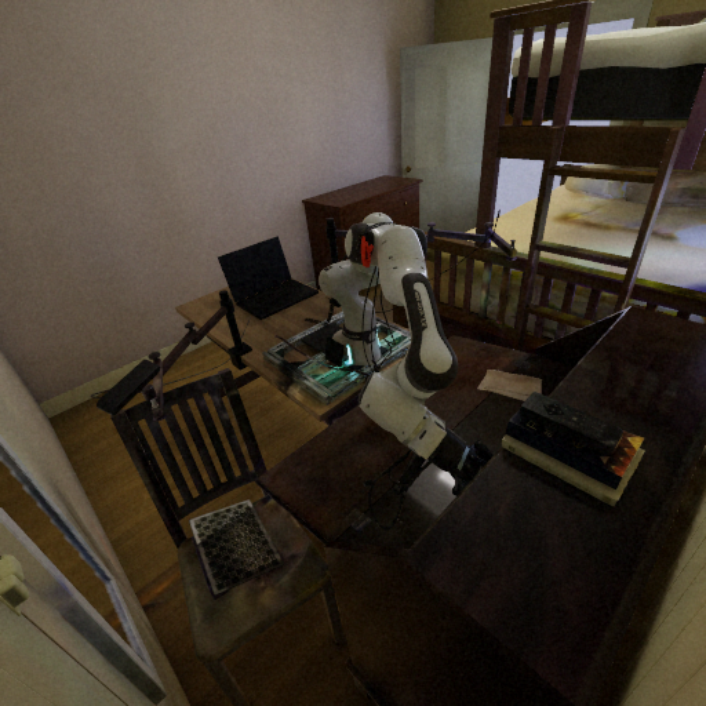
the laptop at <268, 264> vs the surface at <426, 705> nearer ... the surface at <426, 705>
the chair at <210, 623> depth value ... 111.8 cm
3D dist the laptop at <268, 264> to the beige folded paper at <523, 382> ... 144.2 cm
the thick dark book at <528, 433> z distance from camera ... 74.2 cm
